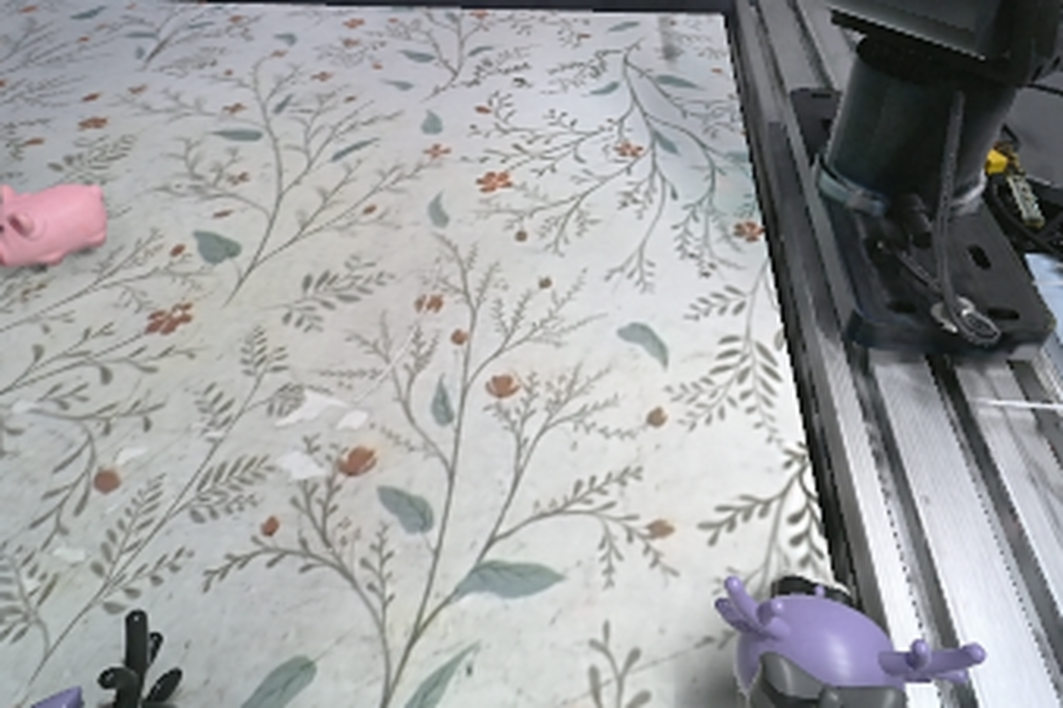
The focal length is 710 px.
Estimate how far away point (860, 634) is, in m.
0.153
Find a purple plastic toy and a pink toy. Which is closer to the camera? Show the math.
Purple plastic toy: pixel (854, 700), depth ≈ 14.1 cm
Pink toy: pixel (67, 208), depth ≈ 30.4 cm
Depths: 14.1 < 30.4
Answer: purple plastic toy
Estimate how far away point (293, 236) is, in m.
0.330
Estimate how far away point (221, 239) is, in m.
0.328
